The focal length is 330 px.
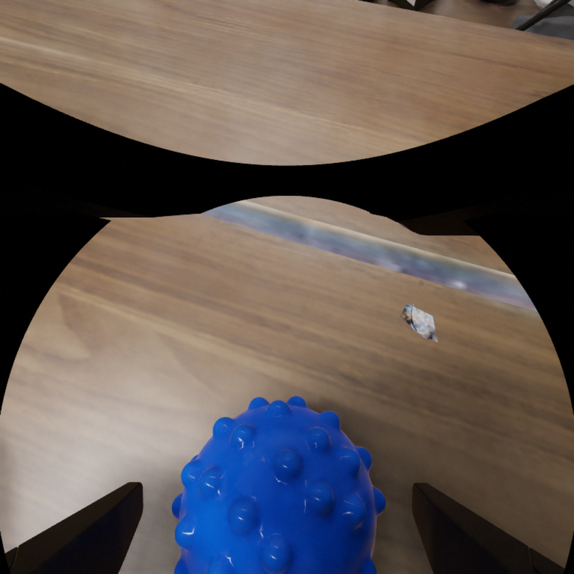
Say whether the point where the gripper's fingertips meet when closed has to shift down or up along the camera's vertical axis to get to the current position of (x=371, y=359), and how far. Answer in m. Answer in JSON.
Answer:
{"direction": "up", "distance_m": 0.033}

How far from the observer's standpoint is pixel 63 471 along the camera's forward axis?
0.13 m

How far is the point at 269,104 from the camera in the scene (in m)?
0.24

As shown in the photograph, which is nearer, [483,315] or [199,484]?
[199,484]

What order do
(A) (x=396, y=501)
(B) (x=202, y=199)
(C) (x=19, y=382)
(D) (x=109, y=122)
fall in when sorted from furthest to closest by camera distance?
(D) (x=109, y=122)
(C) (x=19, y=382)
(A) (x=396, y=501)
(B) (x=202, y=199)

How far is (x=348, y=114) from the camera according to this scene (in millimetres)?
234

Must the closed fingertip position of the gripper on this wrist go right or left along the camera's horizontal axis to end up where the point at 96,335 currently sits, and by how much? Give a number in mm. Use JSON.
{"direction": "left", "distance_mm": 88}

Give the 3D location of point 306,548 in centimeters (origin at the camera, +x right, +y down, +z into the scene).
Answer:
(0.5, 6.0, 7.7)

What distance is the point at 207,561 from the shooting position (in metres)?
0.08

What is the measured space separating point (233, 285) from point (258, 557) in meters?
0.12

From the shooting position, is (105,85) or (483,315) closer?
(483,315)

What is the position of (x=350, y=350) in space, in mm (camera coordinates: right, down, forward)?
(30, 30, 157)

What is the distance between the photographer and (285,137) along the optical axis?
0.22 metres

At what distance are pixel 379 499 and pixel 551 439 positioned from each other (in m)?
0.09

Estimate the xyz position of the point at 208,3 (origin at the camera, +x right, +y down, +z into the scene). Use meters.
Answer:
(-0.071, -0.259, 0.305)

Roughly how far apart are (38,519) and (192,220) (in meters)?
0.15

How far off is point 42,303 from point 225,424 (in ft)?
0.42

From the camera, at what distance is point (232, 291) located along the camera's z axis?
171 millimetres

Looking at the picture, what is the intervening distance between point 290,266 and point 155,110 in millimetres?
158

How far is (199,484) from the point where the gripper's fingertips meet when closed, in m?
0.03

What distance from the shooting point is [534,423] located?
14.2 centimetres

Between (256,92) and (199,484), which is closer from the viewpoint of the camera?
(199,484)

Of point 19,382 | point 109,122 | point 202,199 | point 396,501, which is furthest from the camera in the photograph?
point 109,122

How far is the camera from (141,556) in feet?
0.40

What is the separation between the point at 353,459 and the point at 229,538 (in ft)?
0.12

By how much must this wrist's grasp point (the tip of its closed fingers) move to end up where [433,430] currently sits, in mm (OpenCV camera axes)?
(65, -7, 36)

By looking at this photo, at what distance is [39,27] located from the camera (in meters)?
0.29
